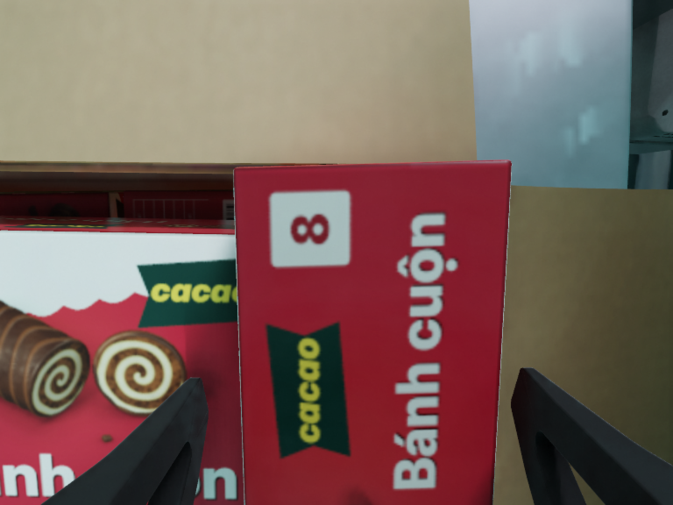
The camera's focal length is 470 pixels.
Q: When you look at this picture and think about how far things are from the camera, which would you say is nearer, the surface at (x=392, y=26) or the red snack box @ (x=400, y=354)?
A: red snack box @ (x=400, y=354)
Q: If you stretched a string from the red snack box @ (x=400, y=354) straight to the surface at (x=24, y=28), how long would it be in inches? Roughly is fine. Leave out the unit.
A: 6
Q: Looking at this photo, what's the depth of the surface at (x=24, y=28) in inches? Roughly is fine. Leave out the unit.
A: 6
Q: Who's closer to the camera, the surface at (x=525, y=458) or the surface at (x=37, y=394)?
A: surface at (x=525, y=458)
